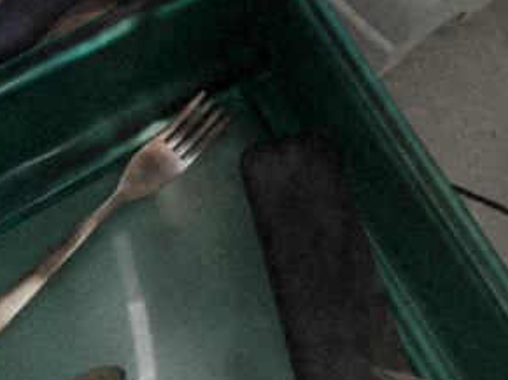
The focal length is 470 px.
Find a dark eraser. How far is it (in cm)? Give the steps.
Location: (335, 349)
Opposite edges: (271, 288), (372, 257)
Size in pixels = sqrt((372 - 271)^2 + (288 - 257)^2) = 106 px
Actual size ≈ 5.1 cm
Depth = focal length * actual size / size in pixels = 470 * 5.1 / 106 = 22.6 cm
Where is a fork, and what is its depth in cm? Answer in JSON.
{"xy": [163, 160], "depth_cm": 25.6}
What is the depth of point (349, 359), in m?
0.209
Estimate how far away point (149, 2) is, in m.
0.204
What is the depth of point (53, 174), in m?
0.255
